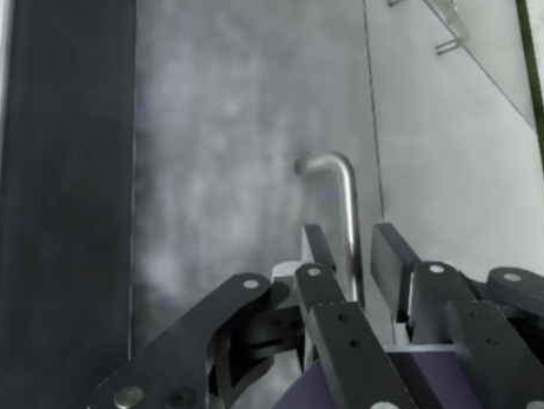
A string stretched from the spot at pixel (167, 235) to the spot at pixel (269, 157) would measure 6 cm.
The straight-line distance between the spot at pixel (463, 209) and the spot at pixel (419, 153) is 9 cm.
The camera is separated from the spot at pixel (422, 55) by 36 cm.
The camera sees the spot at pixel (419, 153) at a depth of 32 cm.
The z-distance from the camera to the spot at pixel (167, 235) is 14 cm.
The distance from the camera to the spot at pixel (269, 157) is 19 cm.
The distance between the lens and the spot at pixel (367, 222) is 24 cm.
The depth of the spot at pixel (8, 376) is 9 cm.
